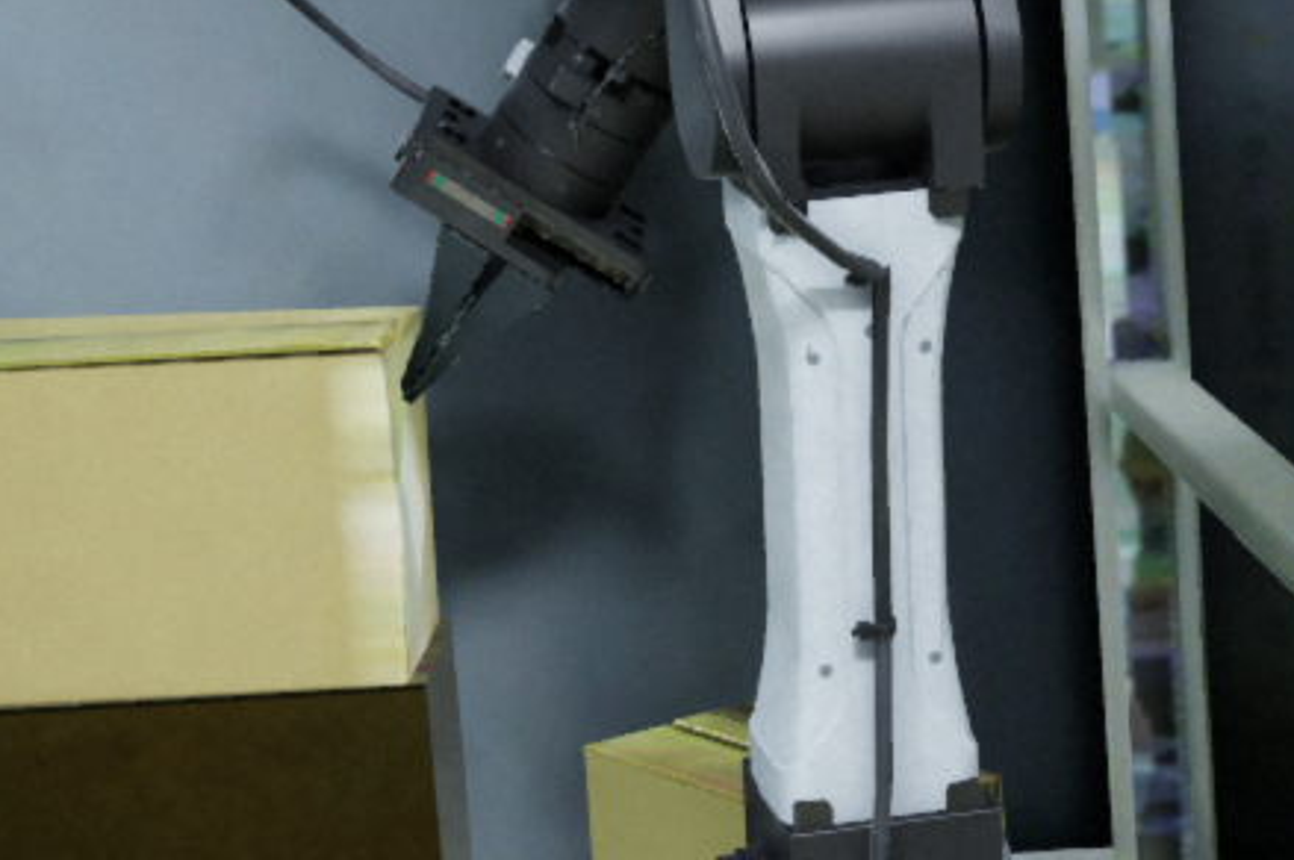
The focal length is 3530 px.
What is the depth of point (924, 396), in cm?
103.4
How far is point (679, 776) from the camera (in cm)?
127.2
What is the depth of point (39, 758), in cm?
131.9
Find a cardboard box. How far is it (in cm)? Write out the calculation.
Pixel: (30, 457)
Opposite edges: (124, 315), (145, 697)
Size in pixels = √((145 - 124)² + (697 - 315)²) = 383 px
Actual size ≈ 15.4 cm
Distance = focal length · actual size / size in pixels = 3530 · 15.4 / 383 = 141.9 cm
